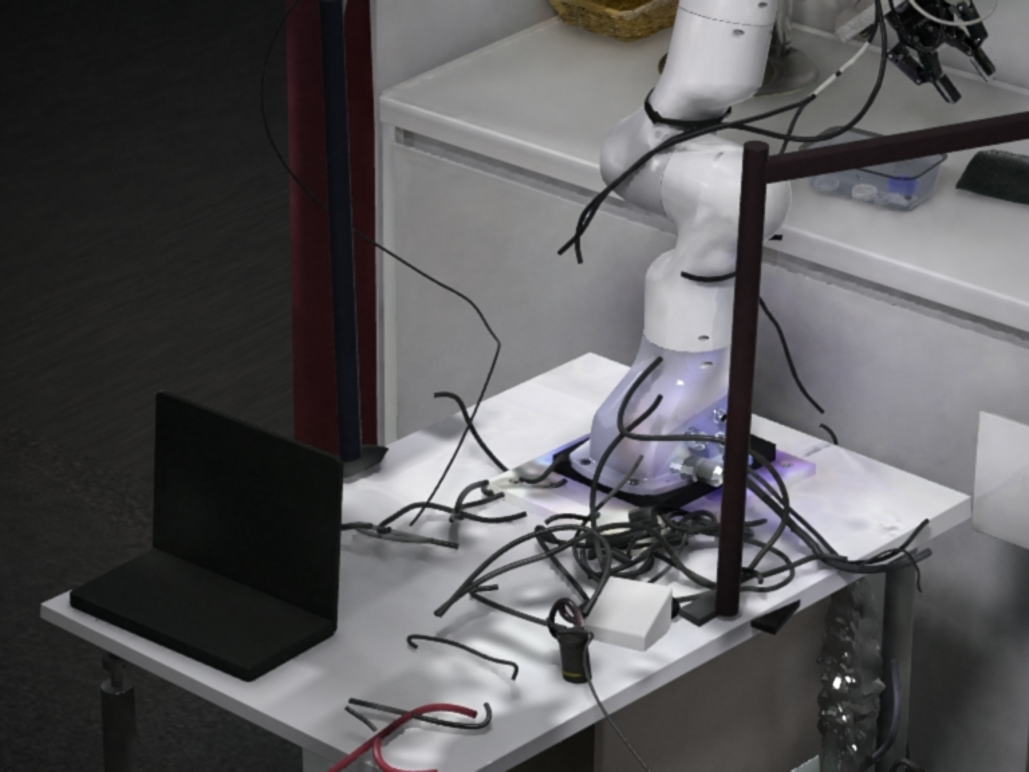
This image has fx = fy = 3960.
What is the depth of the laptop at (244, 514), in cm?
420.6
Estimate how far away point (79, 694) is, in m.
5.63
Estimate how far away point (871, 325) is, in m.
4.92
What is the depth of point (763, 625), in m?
4.32
